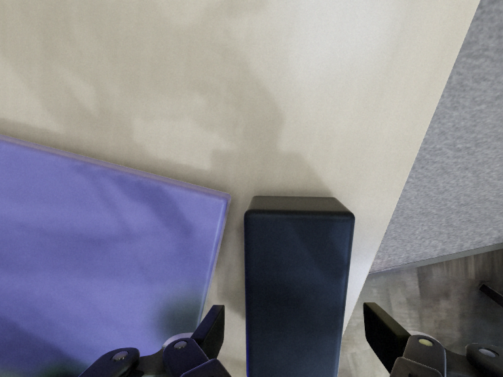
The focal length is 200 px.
**Question:** Looking at the image, how far left or right of the fingertips is the spot at (211,197) (m)? A rough figure will do.
**Answer:** Left: 0.06 m

**Question:** Please estimate how far the spot at (376,131) lies ahead of the gripper tips along its pointing axis. [m] A rough figure will do.
**Answer:** 0.01 m

**Question:** Distance and direction, both horizontal and vertical, from the gripper's aim to the spot at (376,131) (m)? A rough figure will do.
**Answer:** Right: 0.07 m, up: 0.13 m

**Question:** Describe the move, relative to the hand, that would put the fingertips at the spot at (29,365). [m] A rough figure will do.
**Answer:** Left: 0.24 m, down: 0.07 m, forward: 0.06 m

**Question:** Going by the picture from the wrist, should the gripper shift up or shift down to point at the spot at (211,197)?
**Answer:** Up

